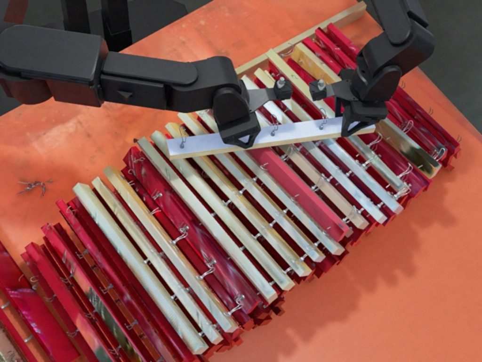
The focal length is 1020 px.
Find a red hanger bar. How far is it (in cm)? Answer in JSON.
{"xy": [154, 187], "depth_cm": 185.5}
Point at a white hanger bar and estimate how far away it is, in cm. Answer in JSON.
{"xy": [189, 143], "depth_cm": 175.4}
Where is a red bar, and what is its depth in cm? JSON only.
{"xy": [299, 192], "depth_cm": 177.5}
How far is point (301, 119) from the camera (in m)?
1.870
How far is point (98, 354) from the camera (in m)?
1.813
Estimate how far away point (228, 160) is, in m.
1.824
